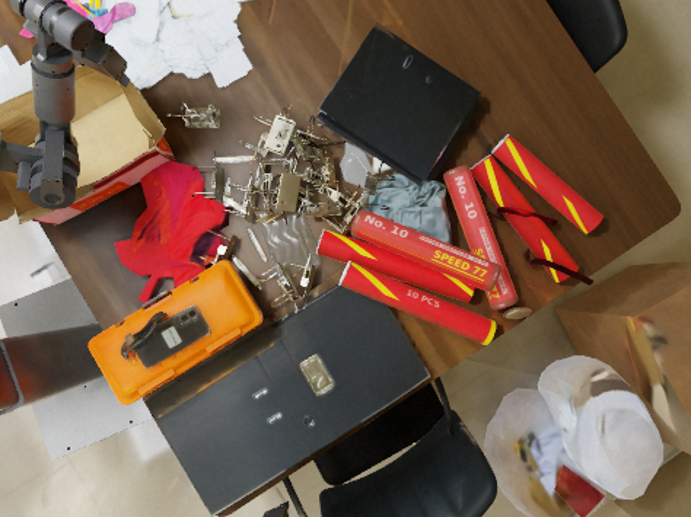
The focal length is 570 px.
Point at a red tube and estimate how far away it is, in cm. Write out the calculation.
Position in the image: (490, 169)
Opposite edges: (481, 162), (569, 276)
Apparent size = sqrt((569 - 481)^2 + (276 - 162)^2) = 144 px
Actual size ≈ 38.0 cm
Depth = focal length * actual size / apparent size = 570 * 38.0 / 144 = 150.4 cm
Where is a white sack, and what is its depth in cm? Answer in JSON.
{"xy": [567, 430], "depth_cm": 192.1}
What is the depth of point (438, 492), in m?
1.524
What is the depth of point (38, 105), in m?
1.055
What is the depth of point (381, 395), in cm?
147.7
